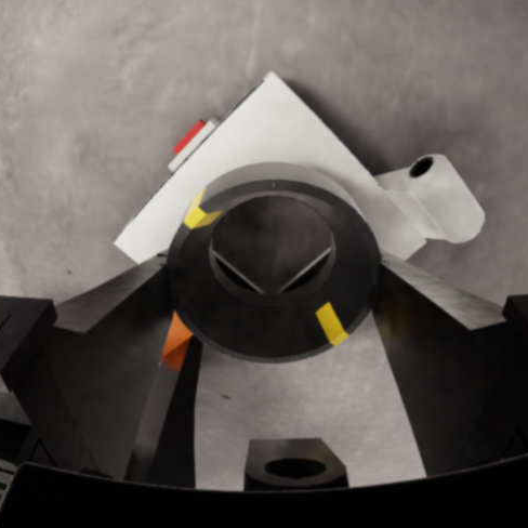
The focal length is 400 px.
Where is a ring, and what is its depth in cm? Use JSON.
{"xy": [302, 309], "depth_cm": 13.1}
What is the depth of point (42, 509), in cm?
2.2
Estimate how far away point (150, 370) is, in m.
0.10
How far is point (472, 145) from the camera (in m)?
0.15
